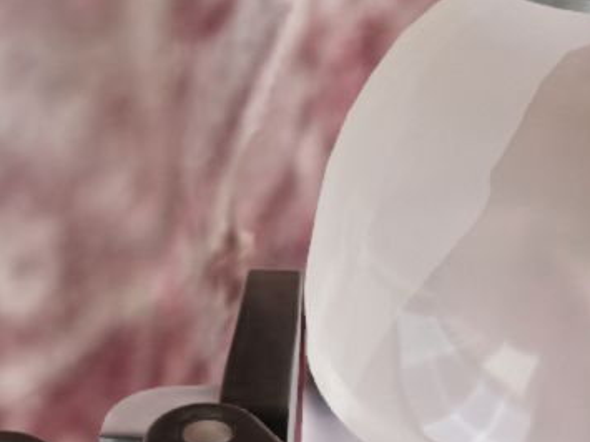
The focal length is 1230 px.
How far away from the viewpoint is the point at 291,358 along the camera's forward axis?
13.5cm

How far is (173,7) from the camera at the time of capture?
0.153 meters

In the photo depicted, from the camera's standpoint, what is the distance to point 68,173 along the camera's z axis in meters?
0.147

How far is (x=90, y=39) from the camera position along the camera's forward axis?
0.143m

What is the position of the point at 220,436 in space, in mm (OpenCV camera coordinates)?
(-7, 20, 115)

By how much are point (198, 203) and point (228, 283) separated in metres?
0.015

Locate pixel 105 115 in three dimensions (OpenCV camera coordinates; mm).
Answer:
(-23, -13, 149)

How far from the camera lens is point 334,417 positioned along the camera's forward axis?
5.93 inches

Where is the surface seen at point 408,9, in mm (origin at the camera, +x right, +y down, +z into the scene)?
(16, -29, 172)

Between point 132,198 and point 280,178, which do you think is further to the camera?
point 280,178

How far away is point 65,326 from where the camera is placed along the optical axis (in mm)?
154

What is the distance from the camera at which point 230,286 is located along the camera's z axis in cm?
17.7

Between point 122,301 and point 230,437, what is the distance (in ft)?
0.161

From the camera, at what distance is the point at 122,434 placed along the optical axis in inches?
4.95

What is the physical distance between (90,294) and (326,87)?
46 mm

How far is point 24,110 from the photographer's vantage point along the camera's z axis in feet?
0.455

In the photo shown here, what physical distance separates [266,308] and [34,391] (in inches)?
1.26

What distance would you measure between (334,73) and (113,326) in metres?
0.048
